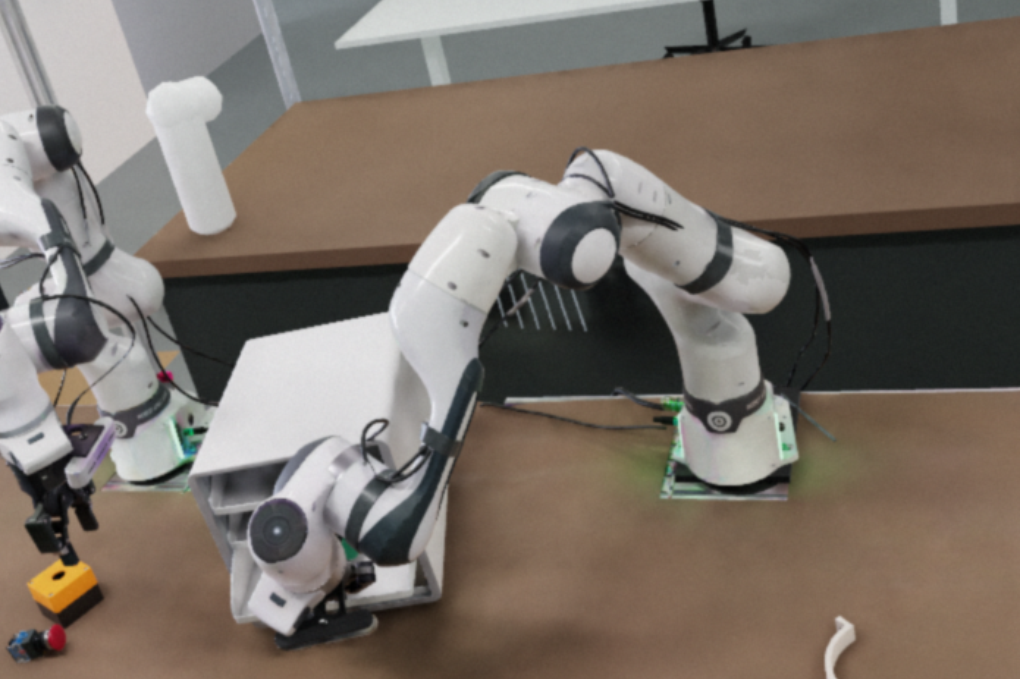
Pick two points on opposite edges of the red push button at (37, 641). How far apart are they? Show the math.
Real span ≈ 8.5 cm
Opposite edges: (9, 651), (64, 632)
Span in pixels = sqrt((64 - 9)^2 + (651 - 632)^2) = 58 px
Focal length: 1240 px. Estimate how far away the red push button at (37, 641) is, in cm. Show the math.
Distance from the camera = focal length * real span / span in pixels = 1240 * 8.5 / 58 = 181.7 cm
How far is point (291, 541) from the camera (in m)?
1.366
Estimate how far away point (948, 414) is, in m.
1.883
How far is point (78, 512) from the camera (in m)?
1.712
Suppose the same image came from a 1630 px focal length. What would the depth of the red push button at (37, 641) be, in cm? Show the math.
Distance from the camera = focal length * real span / span in pixels = 1630 * 8.5 / 58 = 238.9 cm
